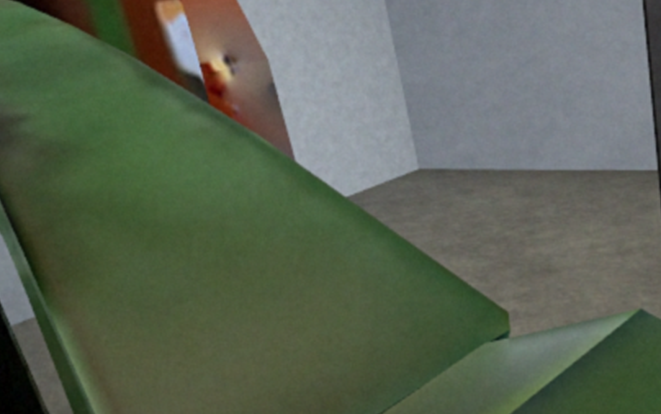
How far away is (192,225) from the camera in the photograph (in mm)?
105

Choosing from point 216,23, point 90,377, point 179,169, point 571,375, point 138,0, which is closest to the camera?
point 571,375

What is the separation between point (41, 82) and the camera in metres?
0.17

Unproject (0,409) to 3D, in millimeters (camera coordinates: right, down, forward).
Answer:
(-289, 178, 497)

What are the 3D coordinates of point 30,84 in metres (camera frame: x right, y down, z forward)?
(-0.088, -0.036, 0.170)

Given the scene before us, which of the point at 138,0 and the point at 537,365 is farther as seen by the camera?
the point at 138,0

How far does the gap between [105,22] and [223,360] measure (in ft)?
1.46

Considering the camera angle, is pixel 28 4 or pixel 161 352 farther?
pixel 28 4

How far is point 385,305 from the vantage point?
0.286ft

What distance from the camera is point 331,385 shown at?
74 millimetres

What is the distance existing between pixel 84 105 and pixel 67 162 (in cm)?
3.5

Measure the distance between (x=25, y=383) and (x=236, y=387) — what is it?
0.52m

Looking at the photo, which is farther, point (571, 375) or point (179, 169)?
point (179, 169)

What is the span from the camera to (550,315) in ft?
5.37

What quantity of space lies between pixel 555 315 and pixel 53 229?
5.574ft

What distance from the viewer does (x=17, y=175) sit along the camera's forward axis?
0.398 ft

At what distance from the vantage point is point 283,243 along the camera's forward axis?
10.1 cm

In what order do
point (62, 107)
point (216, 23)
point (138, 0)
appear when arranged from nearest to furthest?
point (62, 107) → point (138, 0) → point (216, 23)

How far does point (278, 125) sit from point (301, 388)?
0.70 meters

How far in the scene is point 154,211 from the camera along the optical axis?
109 millimetres

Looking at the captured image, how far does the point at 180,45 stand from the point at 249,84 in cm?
24.4

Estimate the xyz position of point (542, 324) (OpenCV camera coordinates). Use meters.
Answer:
(0.582, 0.325, 1.596)

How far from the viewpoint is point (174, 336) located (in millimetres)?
81
